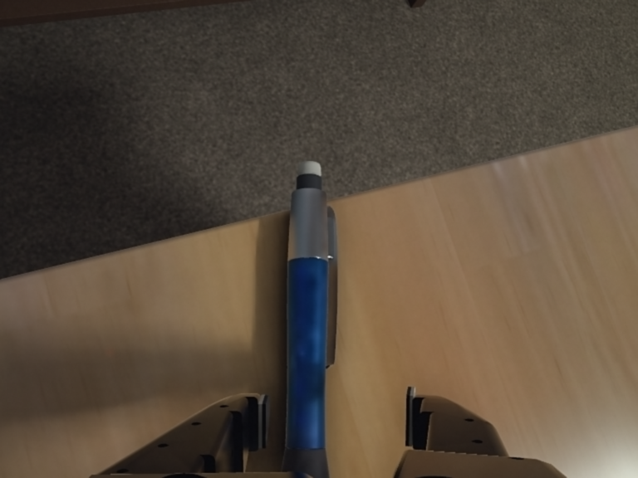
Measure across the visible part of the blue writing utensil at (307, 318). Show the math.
True size ≈ 1.3 cm
Edge pixels: (287, 318), (337, 320)
Size in the image = √((337 − 287)² + (320 − 318)²) = 50 px
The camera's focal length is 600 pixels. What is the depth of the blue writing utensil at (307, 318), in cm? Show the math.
Distance from the camera = focal length × true size / size in the image = 600 × 1.3 / 50 = 15.6 cm
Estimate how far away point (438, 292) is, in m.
0.173
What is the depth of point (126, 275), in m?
0.149
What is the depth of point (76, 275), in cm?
14.6
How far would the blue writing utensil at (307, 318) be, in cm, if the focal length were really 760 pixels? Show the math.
Distance from the camera = focal length × true size / size in the image = 760 × 1.3 / 50 = 19.8 cm
